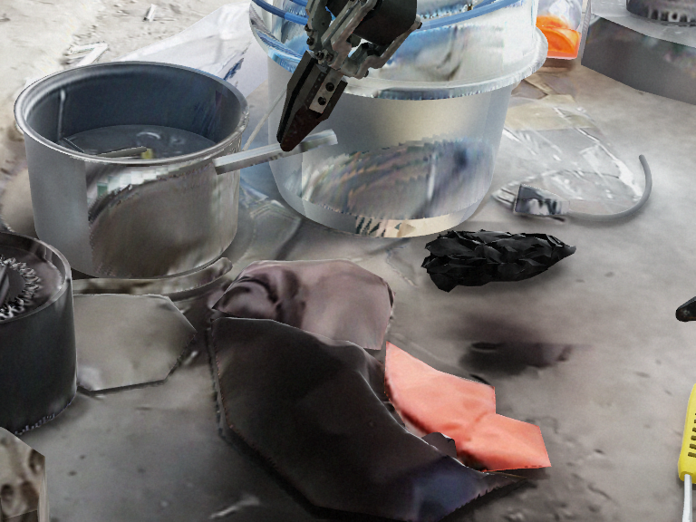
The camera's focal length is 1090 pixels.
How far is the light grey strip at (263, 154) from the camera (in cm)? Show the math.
True size ≈ 7.9 cm
Edges: (214, 167), (336, 136)
Size in the image = √((336 - 214)² + (167 - 136)²) = 126 px
Distance = focal length · true size / size in the image = 1090 · 7.9 / 126 = 68.3 cm
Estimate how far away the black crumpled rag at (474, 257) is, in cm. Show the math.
True size ≈ 11.7 cm
Edges: (421, 266), (564, 243)
Size in the image = √((564 - 421)² + (266 - 243)²) = 145 px
Distance = focal length · true size / size in the image = 1090 · 11.7 / 145 = 88.0 cm
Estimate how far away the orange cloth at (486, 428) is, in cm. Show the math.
True size ≈ 11.3 cm
Edges: (384, 386), (548, 455)
Size in the image = √((548 - 384)² + (455 - 386)²) = 178 px
Distance = focal length · true size / size in the image = 1090 · 11.3 / 178 = 69.2 cm
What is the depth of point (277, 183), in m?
0.924
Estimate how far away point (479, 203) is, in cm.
93.7
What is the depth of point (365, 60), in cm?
64.8
